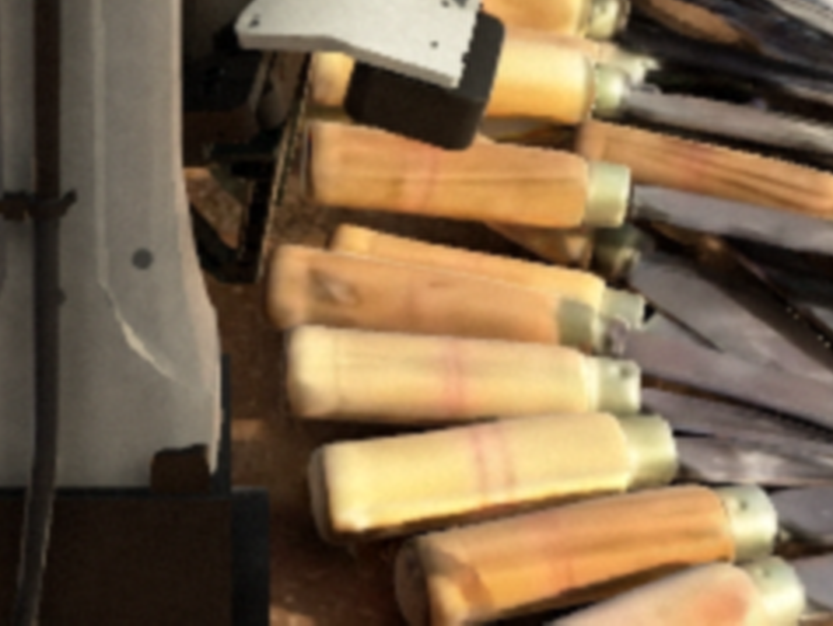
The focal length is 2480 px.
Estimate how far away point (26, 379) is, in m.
0.480
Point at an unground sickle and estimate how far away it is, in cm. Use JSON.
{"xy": [372, 292], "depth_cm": 83.0}
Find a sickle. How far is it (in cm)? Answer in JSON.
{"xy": [495, 180], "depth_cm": 85.0}
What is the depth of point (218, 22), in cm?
75.1
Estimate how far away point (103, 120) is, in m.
0.461
